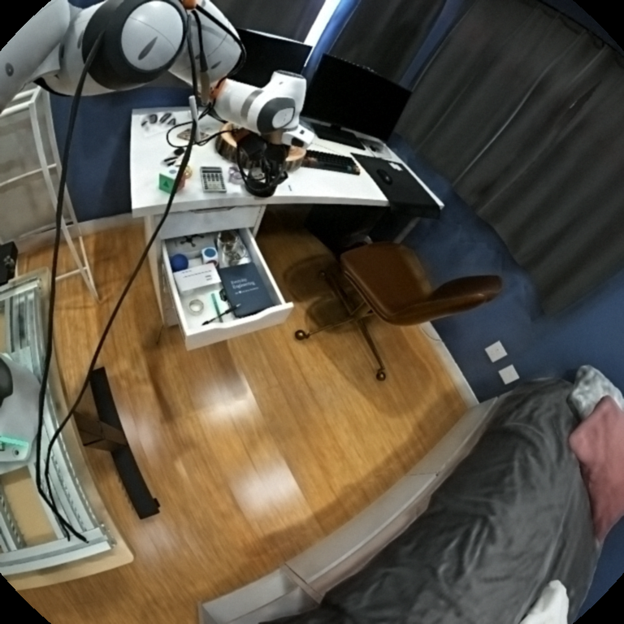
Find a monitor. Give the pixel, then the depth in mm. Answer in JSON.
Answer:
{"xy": [350, 88], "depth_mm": 1039}

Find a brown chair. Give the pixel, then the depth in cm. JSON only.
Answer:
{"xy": [399, 277], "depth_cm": 132.0}

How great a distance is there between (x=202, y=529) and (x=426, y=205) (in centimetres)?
180.7

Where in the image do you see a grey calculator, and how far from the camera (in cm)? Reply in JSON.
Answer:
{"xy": [215, 179], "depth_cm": 74.1}

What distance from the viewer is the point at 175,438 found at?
0.992 m

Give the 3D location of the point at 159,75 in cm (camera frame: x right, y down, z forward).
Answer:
(-14.0, -21.8, 16.4)

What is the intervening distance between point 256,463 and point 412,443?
0.882 meters

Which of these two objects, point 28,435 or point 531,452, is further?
point 531,452

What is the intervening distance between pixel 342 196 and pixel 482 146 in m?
0.926

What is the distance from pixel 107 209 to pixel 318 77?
1.300 meters

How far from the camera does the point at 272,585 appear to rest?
75.5cm

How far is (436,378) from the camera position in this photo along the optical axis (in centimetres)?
172.8

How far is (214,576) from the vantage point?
0.728 m

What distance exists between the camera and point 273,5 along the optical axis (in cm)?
61.7

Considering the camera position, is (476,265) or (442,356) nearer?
(476,265)

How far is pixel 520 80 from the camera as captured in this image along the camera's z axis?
2.515 ft

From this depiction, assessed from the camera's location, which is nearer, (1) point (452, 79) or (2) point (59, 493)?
(2) point (59, 493)

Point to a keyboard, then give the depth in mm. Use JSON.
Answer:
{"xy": [340, 163], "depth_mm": 1058}

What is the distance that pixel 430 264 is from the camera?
1699 millimetres

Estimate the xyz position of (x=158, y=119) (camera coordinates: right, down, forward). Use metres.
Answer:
(-0.629, -0.793, 0.839)

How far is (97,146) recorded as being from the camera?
879 millimetres
